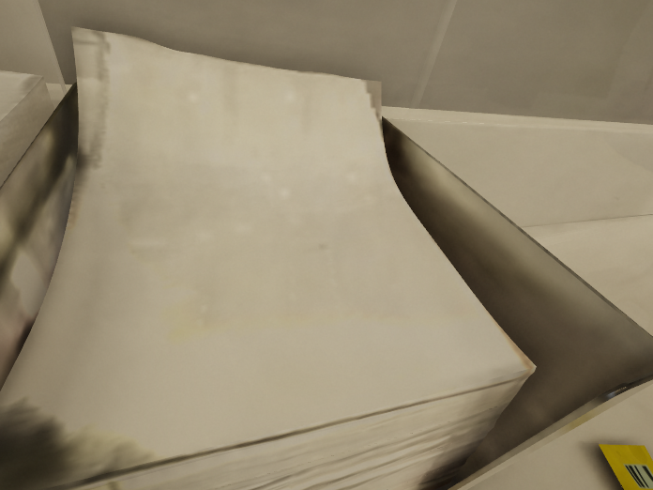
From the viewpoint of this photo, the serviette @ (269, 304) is 0.093m away.
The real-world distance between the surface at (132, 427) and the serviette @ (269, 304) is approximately 0.043m.
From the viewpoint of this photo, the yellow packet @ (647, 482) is 0.155m away.
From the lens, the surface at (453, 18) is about 0.185m away.
